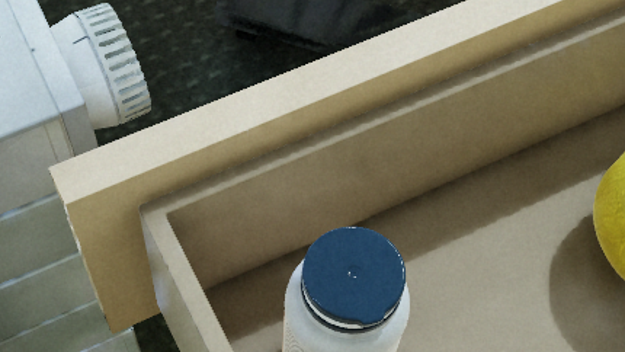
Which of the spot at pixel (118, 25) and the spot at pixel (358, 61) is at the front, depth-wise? the spot at pixel (358, 61)
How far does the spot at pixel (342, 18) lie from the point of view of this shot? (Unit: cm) 118.3 centimeters
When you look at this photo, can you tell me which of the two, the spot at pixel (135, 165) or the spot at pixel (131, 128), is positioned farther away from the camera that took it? the spot at pixel (131, 128)
